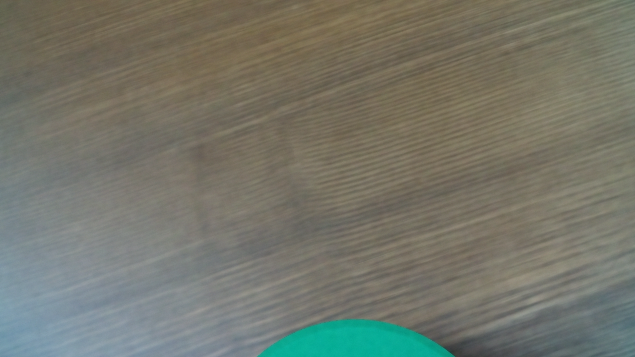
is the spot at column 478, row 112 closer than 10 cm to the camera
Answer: no
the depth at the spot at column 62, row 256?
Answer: 25.4 cm
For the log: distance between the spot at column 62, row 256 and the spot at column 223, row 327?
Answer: 6.8 cm
